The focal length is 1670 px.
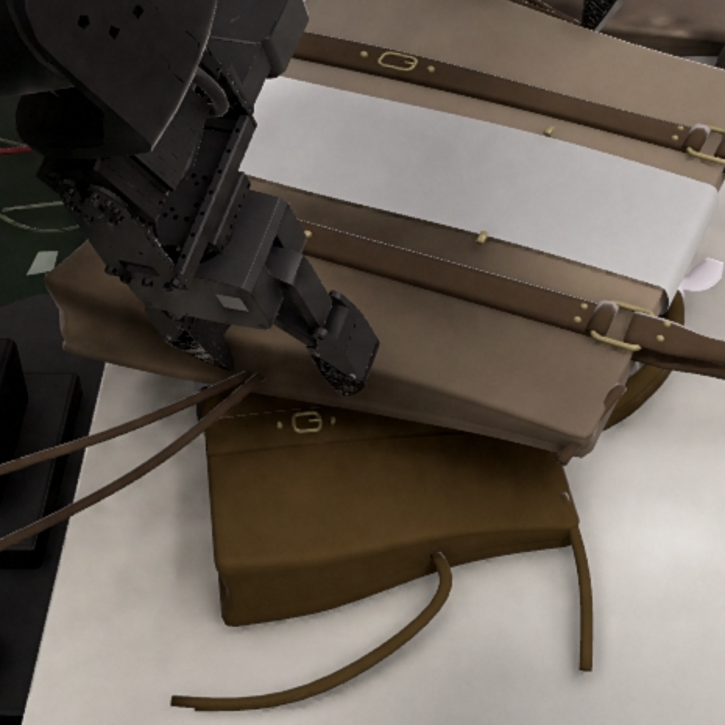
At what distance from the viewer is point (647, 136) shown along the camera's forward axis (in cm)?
113.0

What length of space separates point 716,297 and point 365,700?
1.347 feet

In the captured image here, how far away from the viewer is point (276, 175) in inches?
43.17

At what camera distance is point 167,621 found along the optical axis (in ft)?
3.09

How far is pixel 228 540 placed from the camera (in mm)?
916

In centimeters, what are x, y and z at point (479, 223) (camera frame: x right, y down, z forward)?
(7.3, -8.7, 105.4)

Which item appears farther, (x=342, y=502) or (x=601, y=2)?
(x=601, y=2)

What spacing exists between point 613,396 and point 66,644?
0.34 meters

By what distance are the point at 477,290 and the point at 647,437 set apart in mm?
145

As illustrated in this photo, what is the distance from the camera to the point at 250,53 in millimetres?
819

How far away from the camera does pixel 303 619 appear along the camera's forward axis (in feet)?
3.08

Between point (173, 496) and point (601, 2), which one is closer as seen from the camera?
point (173, 496)

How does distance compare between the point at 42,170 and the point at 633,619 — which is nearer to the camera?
the point at 42,170

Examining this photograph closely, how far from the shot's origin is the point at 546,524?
37.80 inches

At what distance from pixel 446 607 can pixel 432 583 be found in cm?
1.9

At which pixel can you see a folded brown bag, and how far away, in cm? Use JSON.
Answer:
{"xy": [594, 167], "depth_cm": 109.9}

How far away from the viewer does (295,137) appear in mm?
1128

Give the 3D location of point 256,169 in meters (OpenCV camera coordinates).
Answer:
(-0.070, -0.127, 1.102)
